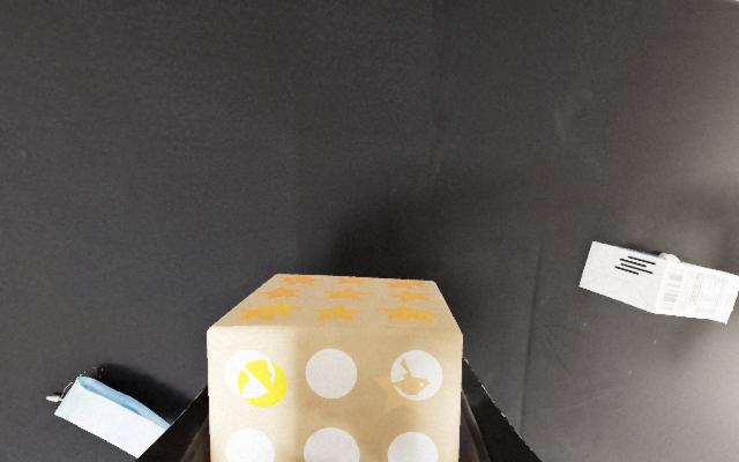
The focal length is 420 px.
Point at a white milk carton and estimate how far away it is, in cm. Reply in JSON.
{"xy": [661, 274], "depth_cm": 30.8}
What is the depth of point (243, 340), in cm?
9.2
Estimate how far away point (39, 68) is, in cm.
19.5
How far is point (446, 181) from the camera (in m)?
0.294
